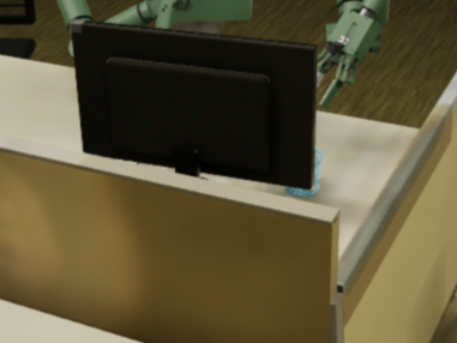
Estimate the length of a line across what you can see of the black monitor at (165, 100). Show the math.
Physical span ≈ 56.2 cm
Edge pixels: (76, 91), (315, 117)
Span in the image = √((315 − 76)² + (117 − 91)²) = 240 px
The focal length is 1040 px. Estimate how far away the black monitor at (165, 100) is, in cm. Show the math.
Depth = focal length × physical span / span in the image = 1040 × 56.2 / 240 = 243.5 cm
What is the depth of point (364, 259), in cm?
207.3
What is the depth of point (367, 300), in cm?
214.1
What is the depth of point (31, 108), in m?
2.93
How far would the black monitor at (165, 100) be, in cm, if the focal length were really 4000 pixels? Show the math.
Depth = focal length × physical span / span in the image = 4000 × 56.2 / 240 = 936.7 cm
